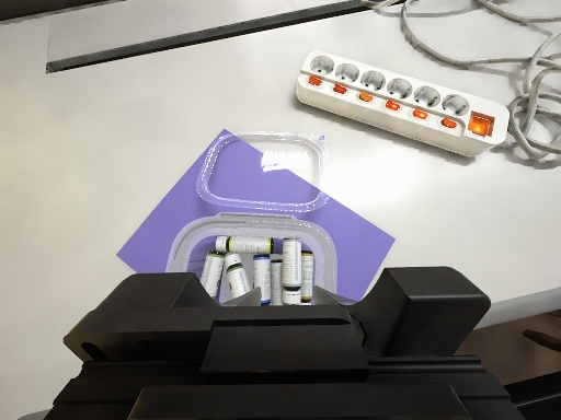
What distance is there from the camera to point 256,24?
380mm

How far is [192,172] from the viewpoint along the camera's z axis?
0.299 metres

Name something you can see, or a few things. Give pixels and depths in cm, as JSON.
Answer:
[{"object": "white bottle", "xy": [307, 261], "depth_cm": 23.8}, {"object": "white power strip", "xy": [358, 101], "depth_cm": 28.2}, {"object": "power strip cable", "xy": [513, 127], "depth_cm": 27.6}]

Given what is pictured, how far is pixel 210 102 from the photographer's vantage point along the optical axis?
33.1cm

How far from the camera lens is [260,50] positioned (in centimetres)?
35.5

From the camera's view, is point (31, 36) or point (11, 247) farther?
point (31, 36)

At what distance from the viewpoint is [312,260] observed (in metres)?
0.244

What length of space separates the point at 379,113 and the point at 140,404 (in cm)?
35.4

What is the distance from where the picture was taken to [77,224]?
28.6 cm

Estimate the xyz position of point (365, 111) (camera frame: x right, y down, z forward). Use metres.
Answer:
(0.134, -0.156, 0.285)

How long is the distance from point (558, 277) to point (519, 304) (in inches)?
2.62

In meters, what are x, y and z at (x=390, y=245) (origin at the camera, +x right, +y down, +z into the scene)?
(0.160, 0.052, 0.264)

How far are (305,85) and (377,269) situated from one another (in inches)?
11.92

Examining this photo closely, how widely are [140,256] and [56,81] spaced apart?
0.400 metres

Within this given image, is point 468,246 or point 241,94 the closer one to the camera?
point 468,246

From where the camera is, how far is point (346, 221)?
274 millimetres

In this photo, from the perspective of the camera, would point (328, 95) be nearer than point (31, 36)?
Yes

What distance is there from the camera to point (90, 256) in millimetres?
274
